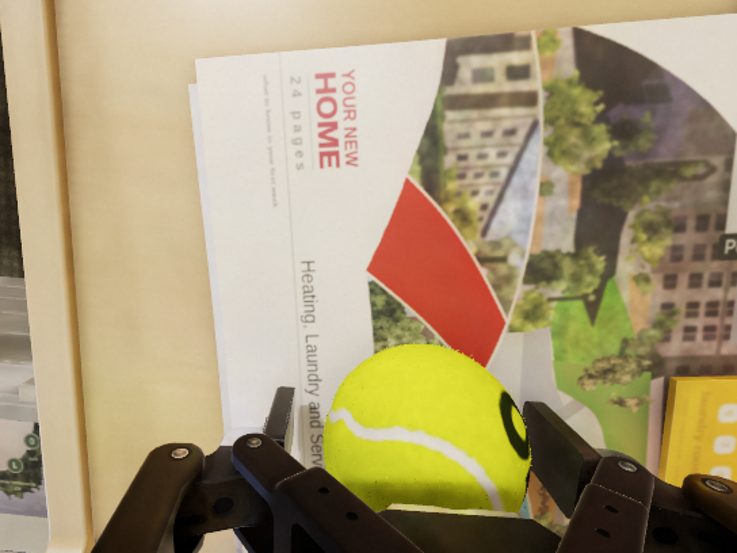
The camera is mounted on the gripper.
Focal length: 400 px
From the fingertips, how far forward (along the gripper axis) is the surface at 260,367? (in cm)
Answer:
About 0.5 cm along the axis.
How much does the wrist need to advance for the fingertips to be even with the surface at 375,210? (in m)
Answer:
0.005 m ahead.
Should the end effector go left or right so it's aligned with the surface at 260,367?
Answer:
The answer is left.
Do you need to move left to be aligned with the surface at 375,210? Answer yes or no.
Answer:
yes
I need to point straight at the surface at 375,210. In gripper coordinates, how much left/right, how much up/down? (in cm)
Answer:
Shift 1.2 cm left and 7.7 cm up.
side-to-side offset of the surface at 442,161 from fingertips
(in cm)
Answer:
Looks like 1.3 cm right.
